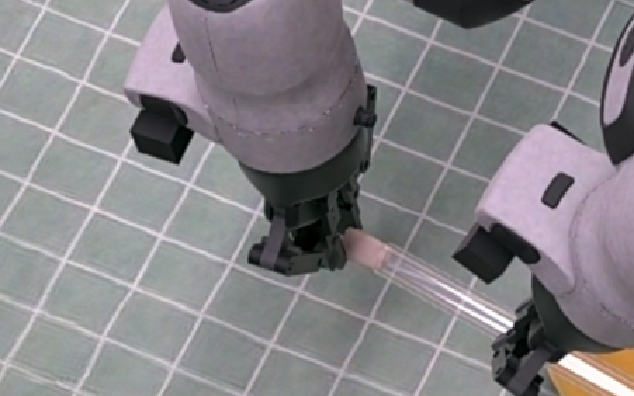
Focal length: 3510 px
nearer to lens (the clear tube @ (456, 297) / pixel (264, 16)) ... Pixel (264, 16).
pixel (526, 70) range from camera ... 2.23 m.
pixel (49, 278) depth value ... 2.18 m.
